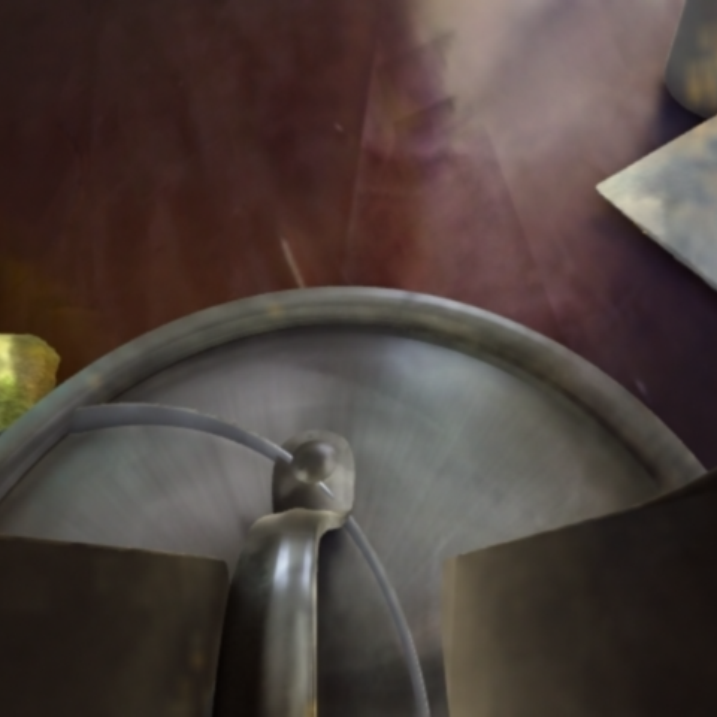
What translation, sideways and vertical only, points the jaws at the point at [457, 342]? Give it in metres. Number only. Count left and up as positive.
-0.025, 0.013
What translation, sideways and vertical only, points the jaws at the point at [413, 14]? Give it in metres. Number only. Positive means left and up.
-0.020, 0.141
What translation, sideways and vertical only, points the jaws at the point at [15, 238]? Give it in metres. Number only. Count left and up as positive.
0.187, 0.021
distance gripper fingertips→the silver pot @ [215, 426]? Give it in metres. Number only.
0.064
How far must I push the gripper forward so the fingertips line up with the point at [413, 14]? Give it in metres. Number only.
0.317
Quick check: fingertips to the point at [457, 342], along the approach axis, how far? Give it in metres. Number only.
0.075
